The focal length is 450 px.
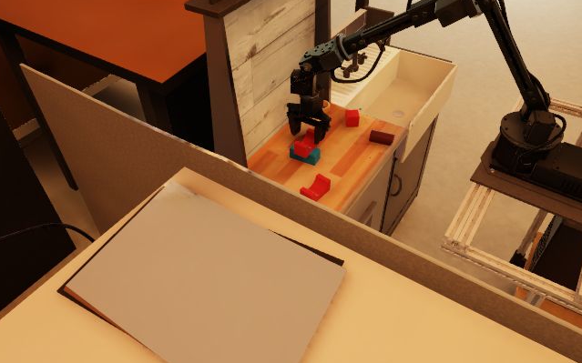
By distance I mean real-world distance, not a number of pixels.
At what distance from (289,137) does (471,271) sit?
0.77 meters

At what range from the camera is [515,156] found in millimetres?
802

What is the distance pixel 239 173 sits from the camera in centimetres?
68.7

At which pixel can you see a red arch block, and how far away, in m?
[305, 149], 0.924 m

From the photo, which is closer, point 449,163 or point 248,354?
point 248,354

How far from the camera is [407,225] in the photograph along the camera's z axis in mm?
1547

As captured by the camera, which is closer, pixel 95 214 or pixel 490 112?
pixel 95 214

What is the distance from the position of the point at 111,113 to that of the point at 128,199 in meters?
0.27

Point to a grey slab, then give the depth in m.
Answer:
(199, 316), 0.522 m

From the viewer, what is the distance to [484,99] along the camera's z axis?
206.3cm

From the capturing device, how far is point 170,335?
1.659 feet

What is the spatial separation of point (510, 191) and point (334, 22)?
81.78 inches

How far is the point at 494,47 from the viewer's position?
239.6 centimetres

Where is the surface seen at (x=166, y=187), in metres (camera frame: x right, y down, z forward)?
(-0.188, 0.010, 0.672)

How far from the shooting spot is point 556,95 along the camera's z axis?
2.08 m

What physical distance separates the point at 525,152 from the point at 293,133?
0.42 meters

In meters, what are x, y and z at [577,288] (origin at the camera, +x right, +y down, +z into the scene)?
(0.424, 0.159, 0.695)

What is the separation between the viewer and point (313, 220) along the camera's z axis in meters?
0.65
